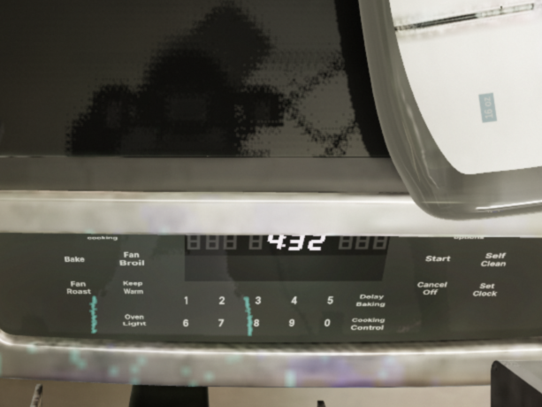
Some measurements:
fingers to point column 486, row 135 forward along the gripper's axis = 0.165 m
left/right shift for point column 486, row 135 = right by 0.112 m
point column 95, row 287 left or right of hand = left
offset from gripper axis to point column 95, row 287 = left by 0.043 m, down by 0.033 m
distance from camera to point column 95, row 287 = 0.387 m
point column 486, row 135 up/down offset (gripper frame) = up by 0.043 m
